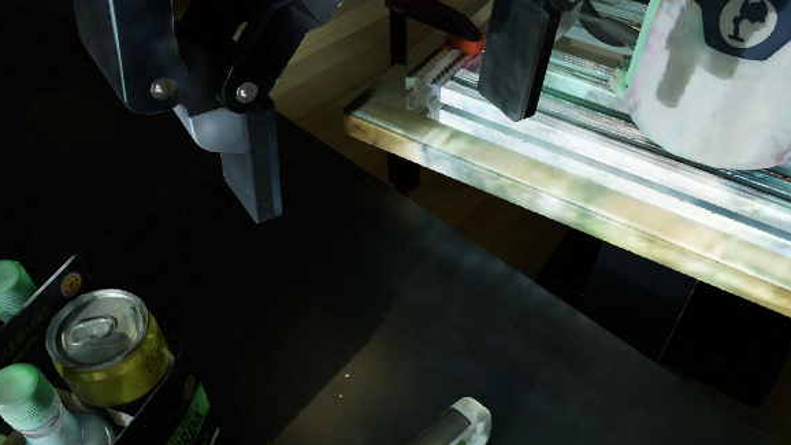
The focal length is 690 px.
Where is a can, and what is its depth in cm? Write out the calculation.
Pixel: (111, 341)
Edge pixels: (68, 387), (157, 323)
Span in the image = √((157 − 68)² + (387 − 323)²) = 110 px
Actual span ≈ 5.6 cm
Depth = focal length × actual span / span in the image = 690 × 5.6 / 110 = 35.1 cm
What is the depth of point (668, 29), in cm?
51.7
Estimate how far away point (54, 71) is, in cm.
79.0
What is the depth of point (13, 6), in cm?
88.5
